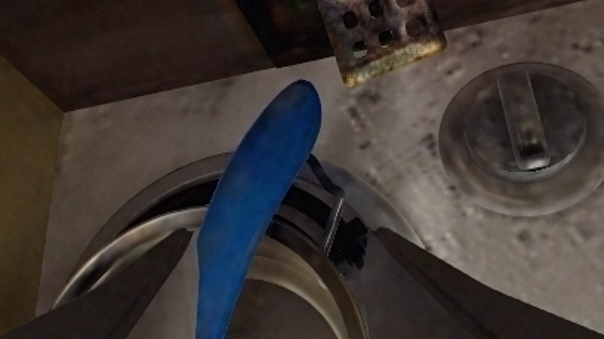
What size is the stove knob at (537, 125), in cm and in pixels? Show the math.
Physical size ≈ 3.6 cm
Endpoints: (464, 125), (585, 125)
Size in pixels = 585 - 464 = 121 px
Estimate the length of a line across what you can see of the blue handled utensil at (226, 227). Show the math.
Physical size ≈ 1.6 cm
Endpoints: (204, 217), (259, 242)
Size in pixels = √((259 - 204)² + (242 - 217)²) = 60 px
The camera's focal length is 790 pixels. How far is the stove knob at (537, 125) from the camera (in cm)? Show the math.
Distance = focal length · physical size / size in pixels = 790 · 3.6 / 121 = 23.5 cm
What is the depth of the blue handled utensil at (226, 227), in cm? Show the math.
Distance = focal length · physical size / size in pixels = 790 · 1.6 / 60 = 21.1 cm
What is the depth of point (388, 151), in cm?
27.2
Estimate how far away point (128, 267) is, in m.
0.089
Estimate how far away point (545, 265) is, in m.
0.236
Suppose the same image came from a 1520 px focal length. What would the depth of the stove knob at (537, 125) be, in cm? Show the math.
Distance = focal length · physical size / size in pixels = 1520 · 3.6 / 121 = 45.2 cm
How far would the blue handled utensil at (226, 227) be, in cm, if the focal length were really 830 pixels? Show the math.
Distance = focal length · physical size / size in pixels = 830 · 1.6 / 60 = 22.1 cm
